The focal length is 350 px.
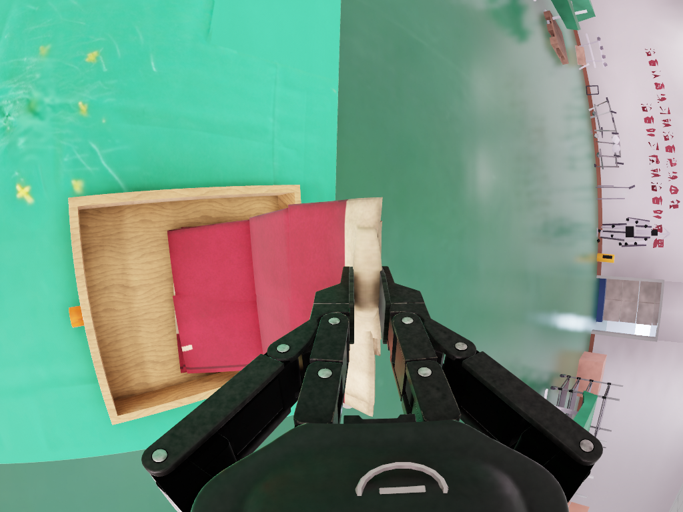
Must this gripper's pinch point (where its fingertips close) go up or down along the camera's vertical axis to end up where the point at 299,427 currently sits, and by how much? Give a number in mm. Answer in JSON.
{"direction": "down", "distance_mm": 28}

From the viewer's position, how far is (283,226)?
0.811 ft

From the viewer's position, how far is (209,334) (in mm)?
321

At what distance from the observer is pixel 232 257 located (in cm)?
31.7

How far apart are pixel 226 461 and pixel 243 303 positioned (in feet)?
0.832

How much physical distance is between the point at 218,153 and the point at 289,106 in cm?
11.5

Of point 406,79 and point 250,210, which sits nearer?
point 250,210

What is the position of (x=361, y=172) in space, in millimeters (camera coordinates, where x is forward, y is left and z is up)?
(1438, -82, 349)

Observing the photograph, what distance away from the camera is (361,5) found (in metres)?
1.401

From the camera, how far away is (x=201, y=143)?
337 mm

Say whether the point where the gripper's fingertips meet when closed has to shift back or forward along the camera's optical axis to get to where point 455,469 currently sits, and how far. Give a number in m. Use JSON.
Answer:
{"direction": "back", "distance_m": 0.117}

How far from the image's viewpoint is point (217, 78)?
1.117ft

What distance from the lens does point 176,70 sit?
308 mm

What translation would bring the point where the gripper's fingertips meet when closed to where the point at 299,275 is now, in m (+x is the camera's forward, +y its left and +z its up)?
(0.062, 0.041, -0.002)

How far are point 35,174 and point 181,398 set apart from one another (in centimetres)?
25.2

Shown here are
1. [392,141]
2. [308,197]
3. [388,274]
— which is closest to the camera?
[388,274]

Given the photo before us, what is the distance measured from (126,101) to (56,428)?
13.10 inches

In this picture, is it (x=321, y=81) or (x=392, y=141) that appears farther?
(x=392, y=141)

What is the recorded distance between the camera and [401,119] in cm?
160.3

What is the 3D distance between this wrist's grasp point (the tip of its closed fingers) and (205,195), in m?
0.202

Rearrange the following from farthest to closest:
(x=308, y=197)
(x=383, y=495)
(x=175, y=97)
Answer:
(x=308, y=197) → (x=175, y=97) → (x=383, y=495)

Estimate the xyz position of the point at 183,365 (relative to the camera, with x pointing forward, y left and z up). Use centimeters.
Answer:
(32.3, 16.1, -11.2)

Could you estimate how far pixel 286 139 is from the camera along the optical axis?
1.329 feet

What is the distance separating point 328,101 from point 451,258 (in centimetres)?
163.3

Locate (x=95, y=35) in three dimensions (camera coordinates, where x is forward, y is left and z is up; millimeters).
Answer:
(244, 248, 222)

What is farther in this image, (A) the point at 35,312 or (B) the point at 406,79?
(B) the point at 406,79

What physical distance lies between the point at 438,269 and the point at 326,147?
4.963ft
